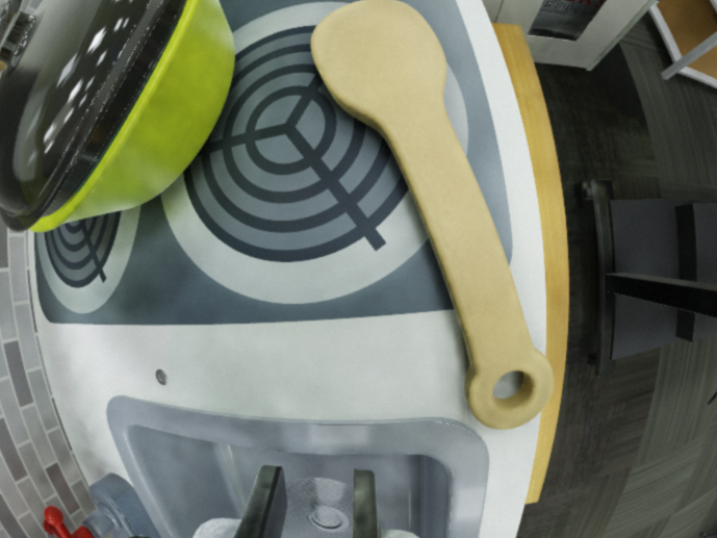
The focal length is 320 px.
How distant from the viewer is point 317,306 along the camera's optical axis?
0.327 ft

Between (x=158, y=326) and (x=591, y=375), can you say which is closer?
(x=158, y=326)

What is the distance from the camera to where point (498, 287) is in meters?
0.081

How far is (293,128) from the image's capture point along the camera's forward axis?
0.098 meters

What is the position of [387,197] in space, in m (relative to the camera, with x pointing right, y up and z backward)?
(0.009, 0.022, -0.095)

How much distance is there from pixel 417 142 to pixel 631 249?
3.235 ft

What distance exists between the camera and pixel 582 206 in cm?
84.8

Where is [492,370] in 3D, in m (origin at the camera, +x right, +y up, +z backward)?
(0.039, -0.029, -0.082)

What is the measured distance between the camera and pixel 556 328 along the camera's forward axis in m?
0.557

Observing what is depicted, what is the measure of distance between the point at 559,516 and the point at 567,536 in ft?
0.711

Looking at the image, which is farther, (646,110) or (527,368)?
(646,110)

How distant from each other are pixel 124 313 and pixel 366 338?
4.27 inches

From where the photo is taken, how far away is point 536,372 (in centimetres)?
8.0

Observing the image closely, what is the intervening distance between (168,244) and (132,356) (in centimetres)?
5.8

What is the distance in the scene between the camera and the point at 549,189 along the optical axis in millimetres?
545

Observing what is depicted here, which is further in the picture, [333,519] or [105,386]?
[333,519]

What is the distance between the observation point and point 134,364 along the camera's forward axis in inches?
4.51
